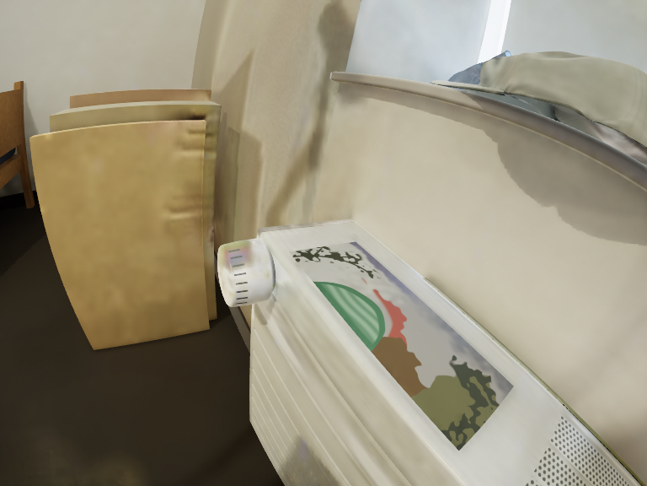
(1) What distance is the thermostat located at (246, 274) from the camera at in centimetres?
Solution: Approximately 22.6 cm
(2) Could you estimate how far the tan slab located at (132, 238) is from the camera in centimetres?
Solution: Approximately 58.2 cm
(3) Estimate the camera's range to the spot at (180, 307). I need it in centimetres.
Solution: Approximately 76.2 cm
